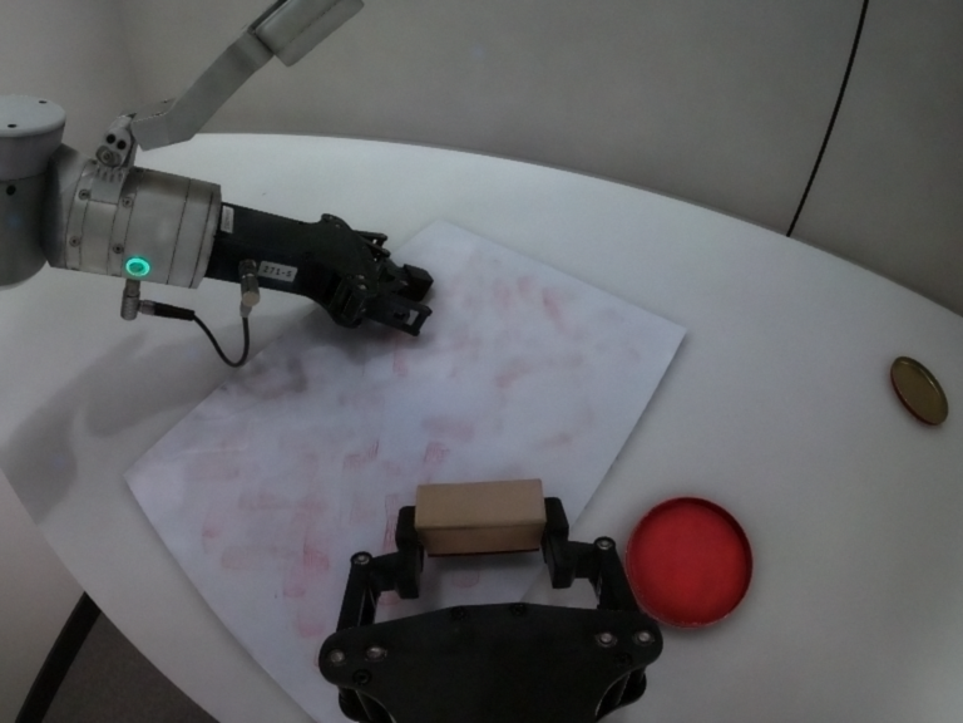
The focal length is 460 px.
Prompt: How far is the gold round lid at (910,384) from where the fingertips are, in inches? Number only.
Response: 13.9

